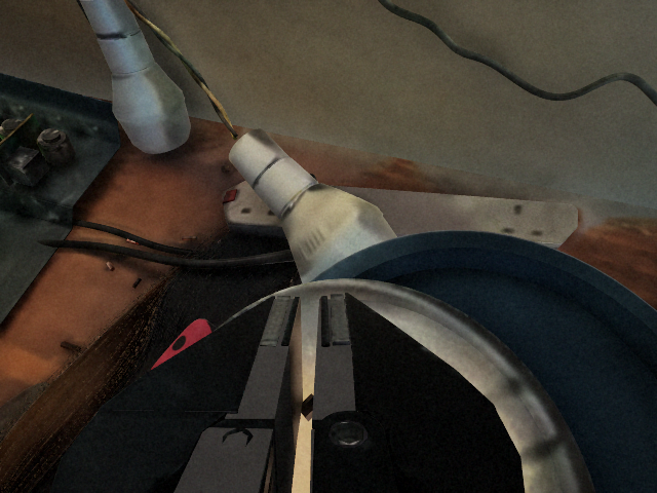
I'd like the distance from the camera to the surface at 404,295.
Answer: Approx. 13.0 centimeters
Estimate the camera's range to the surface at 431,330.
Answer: Approx. 12.7 centimeters
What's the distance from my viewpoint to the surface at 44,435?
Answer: Approx. 21.2 centimeters
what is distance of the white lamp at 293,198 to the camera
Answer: Approx. 23.6 centimeters
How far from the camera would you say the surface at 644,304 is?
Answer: Approx. 13.3 centimeters
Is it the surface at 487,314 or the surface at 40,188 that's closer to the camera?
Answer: The surface at 487,314
